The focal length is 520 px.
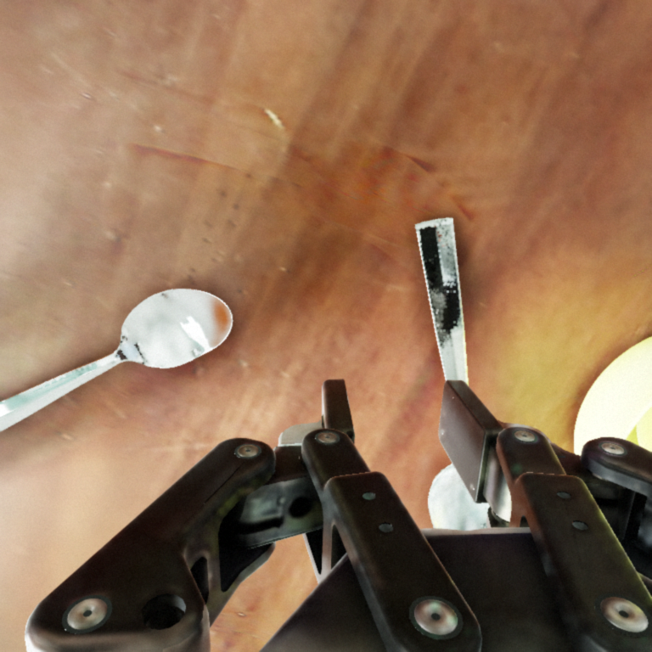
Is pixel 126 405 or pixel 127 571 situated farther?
pixel 126 405

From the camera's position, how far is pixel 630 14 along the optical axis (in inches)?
7.22

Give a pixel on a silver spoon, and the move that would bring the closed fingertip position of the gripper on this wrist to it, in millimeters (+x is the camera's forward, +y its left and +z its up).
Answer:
[441, 239], offset (32, -24, 60)

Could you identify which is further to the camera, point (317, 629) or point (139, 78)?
point (139, 78)

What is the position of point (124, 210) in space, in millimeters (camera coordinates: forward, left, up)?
(198, 77, 44)

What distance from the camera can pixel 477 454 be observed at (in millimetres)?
136

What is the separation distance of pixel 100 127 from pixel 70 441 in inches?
5.24

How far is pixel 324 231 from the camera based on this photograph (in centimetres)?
20.3

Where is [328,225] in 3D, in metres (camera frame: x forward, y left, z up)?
(0.203, -0.001, 0.039)

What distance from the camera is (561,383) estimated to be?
228 mm

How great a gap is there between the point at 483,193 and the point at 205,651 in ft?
0.588

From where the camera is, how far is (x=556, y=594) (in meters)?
0.077

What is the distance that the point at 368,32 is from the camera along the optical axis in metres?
0.182

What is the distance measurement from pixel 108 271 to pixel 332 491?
15.0cm

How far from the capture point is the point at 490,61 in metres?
0.187

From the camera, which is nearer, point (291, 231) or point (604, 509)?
point (604, 509)

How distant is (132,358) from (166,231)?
0.054 m

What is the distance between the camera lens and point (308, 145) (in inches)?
7.60
